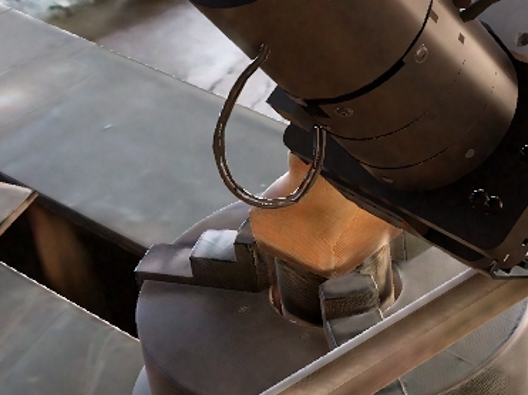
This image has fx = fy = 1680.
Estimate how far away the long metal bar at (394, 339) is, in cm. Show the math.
Actual span ≈ 1.9 cm
Edges: (382, 320), (413, 369)
Span in the image = √((413 - 382)² + (369 - 320)²) = 58 px
Depth = focal length × actual span / span in the image = 1680 × 1.9 / 58 = 55.0 cm
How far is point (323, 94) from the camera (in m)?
0.473
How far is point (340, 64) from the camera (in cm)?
46.1
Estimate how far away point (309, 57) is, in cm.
45.6
